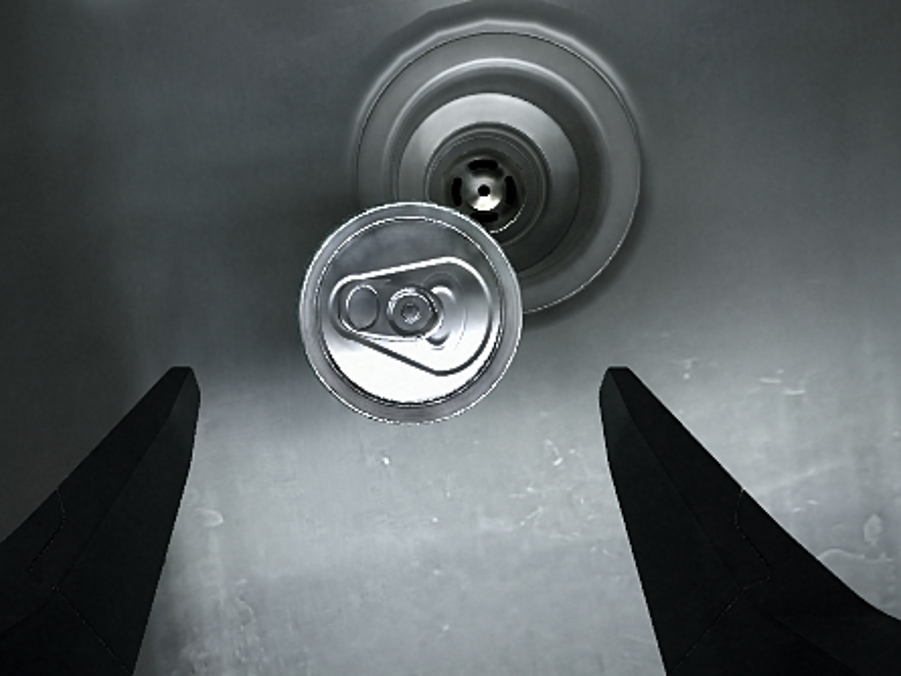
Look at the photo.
(1) how far do I still have to push forward to be even with the point at (375, 57)
1: 31cm
2: 118cm
3: 16cm
4: 61cm
Solution: 3
(2) Distance between end-effector fingertips and the point at (513, 245)?
1: 35cm
2: 8cm
3: 17cm
4: 4cm
Solution: 3
(3) 10cm forward along the gripper axis — would that still leave it short of the point at (592, 456)?
1: No
2: Yes
Solution: 1
(4) Is the gripper going to be short of the can at (399, 353) even after moving 2.6cm in the direction it points?
1: Yes
2: No
Solution: 2
(5) Side offset from my fingertips to the point at (375, 57)?
Solution: 1cm to the left
